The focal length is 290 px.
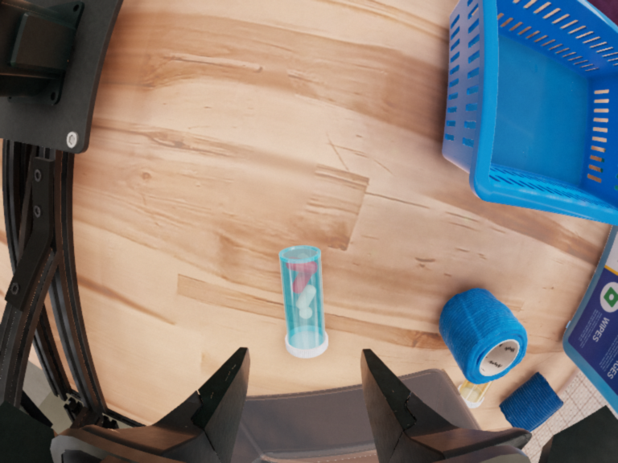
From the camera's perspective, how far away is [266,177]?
152mm

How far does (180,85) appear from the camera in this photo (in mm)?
136

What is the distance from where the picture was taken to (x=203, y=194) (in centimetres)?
15.6

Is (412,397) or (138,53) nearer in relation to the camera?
(412,397)

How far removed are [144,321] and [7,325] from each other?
10.9cm

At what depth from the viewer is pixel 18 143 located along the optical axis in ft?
0.414

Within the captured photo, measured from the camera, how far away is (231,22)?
125 mm

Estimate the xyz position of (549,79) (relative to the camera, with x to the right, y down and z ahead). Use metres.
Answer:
(0.157, -0.100, 0.124)

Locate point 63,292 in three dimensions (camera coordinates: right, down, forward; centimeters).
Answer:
(-18.5, 4.6, 15.8)

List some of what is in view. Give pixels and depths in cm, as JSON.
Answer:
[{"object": "blue basket", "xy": [538, 138], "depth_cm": 13.7}, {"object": "blue tape roll", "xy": [500, 341], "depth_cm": 12.8}, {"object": "dark blue block", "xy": [524, 407], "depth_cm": 18.1}, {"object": "blue pill bottle", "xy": [304, 288], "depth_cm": 14.7}]

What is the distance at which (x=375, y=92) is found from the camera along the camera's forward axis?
13.7 centimetres

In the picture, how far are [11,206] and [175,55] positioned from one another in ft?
0.568

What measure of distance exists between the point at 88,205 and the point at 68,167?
0.030 meters

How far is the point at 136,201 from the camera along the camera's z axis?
0.157 m

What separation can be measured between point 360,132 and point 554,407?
0.298 metres

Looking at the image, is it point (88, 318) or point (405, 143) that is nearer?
point (405, 143)

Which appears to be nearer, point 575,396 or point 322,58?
point 322,58

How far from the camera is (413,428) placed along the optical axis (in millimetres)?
67
